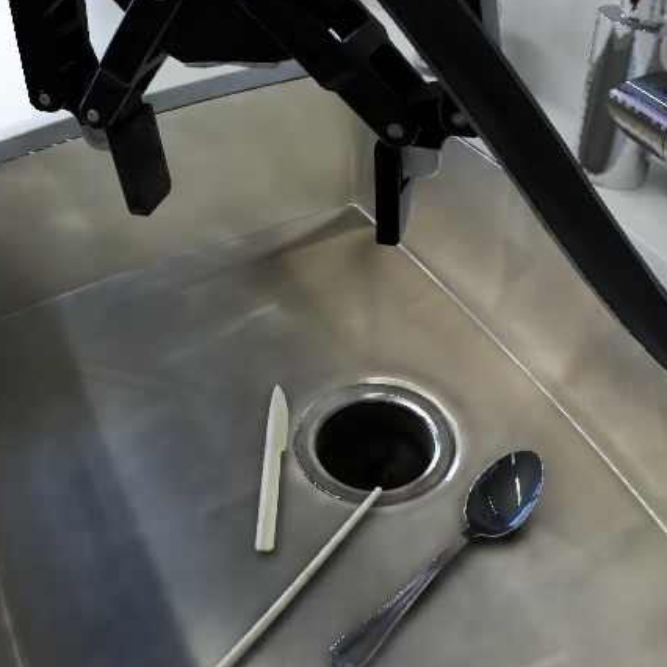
How far does the long stick at pixel (x=255, y=633) lie from the point of view of this shot? Report lengths in mm. 400 mm
The metal spoon at pixel (x=509, y=478) or pixel (x=364, y=324): which one is farther away from the camera? pixel (x=364, y=324)
The pale utensil at pixel (x=276, y=425) from the long stick at pixel (x=255, y=633), distance? Report lengths in mm. 166 mm
What's the depth to the pale utensil at pixel (x=276, y=425)? Report lengths in mm. 528 mm
From where this photo was taken, how far away is pixel (x=302, y=467)? Report lengths in mm. 508 mm
I want to know how far the metal spoon at pixel (x=509, y=478) is from pixel (x=479, y=360). Report lengths in mm. 129 mm
